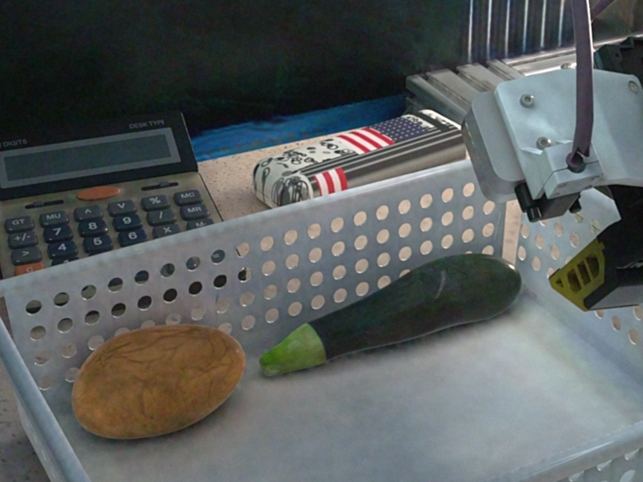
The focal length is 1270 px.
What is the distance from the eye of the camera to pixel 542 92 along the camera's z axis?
52.6cm

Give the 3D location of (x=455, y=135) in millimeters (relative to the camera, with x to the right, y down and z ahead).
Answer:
(96, -75, 914)

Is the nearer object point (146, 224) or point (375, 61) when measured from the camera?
point (146, 224)

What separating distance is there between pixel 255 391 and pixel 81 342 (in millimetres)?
97

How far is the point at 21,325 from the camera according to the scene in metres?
0.645

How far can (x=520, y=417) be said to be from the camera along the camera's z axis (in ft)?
2.189

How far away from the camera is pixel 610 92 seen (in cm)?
53.4

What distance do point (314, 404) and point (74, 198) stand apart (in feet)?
0.869

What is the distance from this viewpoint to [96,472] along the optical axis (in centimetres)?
63.4

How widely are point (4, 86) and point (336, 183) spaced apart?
0.264m

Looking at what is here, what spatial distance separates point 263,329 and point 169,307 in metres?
0.062

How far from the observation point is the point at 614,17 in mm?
1153

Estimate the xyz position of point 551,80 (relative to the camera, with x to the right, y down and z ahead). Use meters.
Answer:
(0.096, -0.067, 0.528)

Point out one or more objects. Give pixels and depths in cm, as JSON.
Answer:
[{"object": "dark eggplant", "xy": [391, 309], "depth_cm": 70.9}, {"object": "brown potato", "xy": [152, 367], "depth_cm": 63.9}]

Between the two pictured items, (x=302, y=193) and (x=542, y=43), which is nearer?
(x=302, y=193)

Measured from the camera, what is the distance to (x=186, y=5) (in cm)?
96.7

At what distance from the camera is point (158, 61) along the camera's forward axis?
0.978 metres

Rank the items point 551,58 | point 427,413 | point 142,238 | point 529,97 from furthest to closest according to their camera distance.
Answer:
point 551,58
point 142,238
point 427,413
point 529,97
